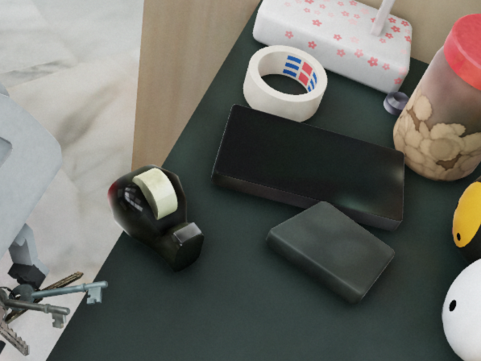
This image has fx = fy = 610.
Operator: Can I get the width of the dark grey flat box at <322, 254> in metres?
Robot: 0.100
